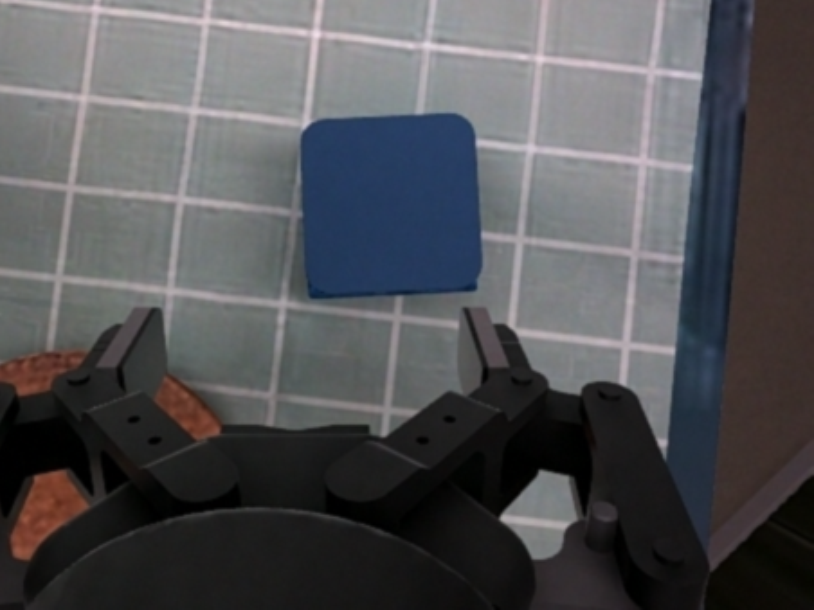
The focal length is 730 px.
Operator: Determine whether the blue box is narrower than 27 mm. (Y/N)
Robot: N.
